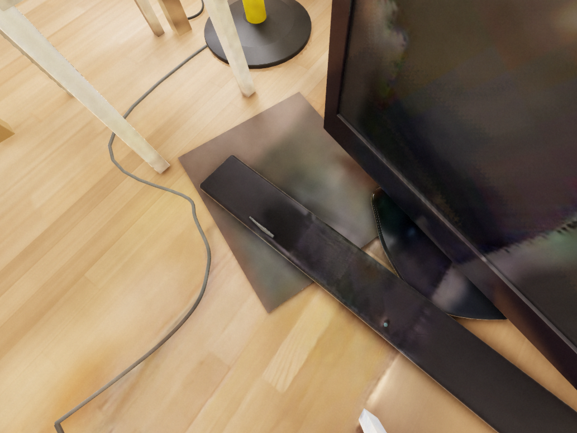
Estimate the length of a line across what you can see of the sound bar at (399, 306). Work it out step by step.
Real size ≈ 11.8 cm
Edges: (379, 334), (413, 288)
Apparent size = √((413 - 379)² + (334 - 288)²) = 57 px
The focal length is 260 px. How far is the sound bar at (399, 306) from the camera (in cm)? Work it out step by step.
Depth = focal length · real size / apparent size = 260 · 11.8 / 57 = 53.8 cm
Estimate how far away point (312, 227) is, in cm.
58.7
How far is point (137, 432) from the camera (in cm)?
48.7
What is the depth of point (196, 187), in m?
0.657
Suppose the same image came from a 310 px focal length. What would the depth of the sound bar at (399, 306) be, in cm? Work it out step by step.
Depth = focal length · real size / apparent size = 310 · 11.8 / 57 = 64.2 cm
